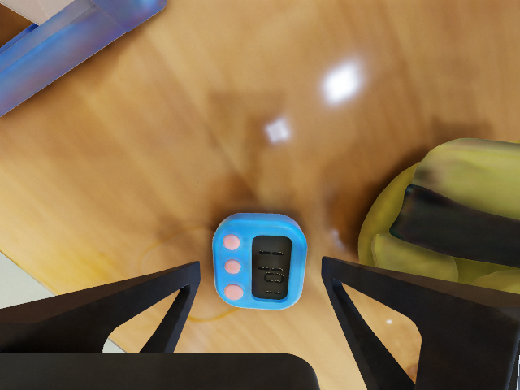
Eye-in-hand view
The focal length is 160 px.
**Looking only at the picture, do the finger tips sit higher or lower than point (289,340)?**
higher

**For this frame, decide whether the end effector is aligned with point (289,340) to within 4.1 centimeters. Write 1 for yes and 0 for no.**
0

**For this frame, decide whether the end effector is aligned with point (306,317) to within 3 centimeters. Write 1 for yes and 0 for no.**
0

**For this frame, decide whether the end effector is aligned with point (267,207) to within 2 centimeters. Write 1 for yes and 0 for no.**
0

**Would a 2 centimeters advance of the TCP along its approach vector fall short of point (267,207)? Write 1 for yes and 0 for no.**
0

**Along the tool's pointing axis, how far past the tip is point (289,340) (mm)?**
27 millimeters

